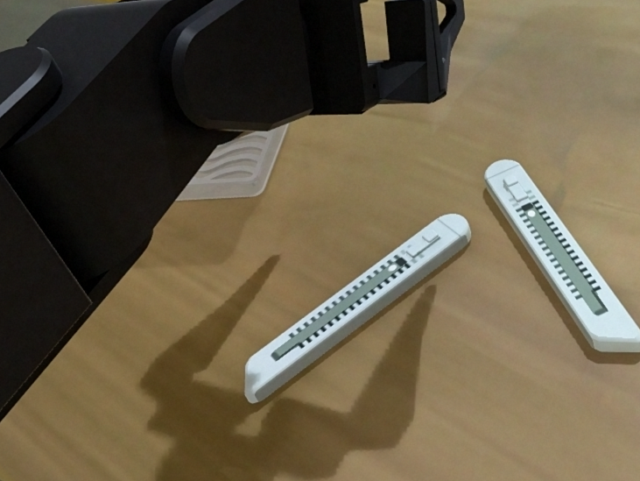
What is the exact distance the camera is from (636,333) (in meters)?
0.492

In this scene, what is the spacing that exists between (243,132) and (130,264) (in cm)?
8.4

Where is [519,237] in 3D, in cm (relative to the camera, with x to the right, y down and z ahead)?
(10.9, -0.1, 56.7)

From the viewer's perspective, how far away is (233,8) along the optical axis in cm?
38.9

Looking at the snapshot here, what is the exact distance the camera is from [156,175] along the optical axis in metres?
0.373

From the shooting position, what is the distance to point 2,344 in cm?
32.6

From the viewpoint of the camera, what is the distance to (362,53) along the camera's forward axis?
0.442m

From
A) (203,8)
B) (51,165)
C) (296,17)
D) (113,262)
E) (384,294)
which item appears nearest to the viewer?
(51,165)

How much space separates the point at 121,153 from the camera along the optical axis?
358 mm

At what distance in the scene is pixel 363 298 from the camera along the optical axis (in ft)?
1.842

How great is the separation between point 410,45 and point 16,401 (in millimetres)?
221

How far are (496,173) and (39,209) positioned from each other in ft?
1.043

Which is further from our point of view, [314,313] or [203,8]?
[314,313]

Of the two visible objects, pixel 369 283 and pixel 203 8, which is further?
pixel 369 283

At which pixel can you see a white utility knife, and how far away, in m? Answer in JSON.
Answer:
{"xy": [276, 371], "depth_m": 0.546}

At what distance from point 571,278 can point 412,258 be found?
0.290 ft

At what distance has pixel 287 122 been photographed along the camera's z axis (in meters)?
0.425

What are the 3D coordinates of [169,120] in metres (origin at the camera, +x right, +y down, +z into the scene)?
(-0.054, -0.043, 0.377)
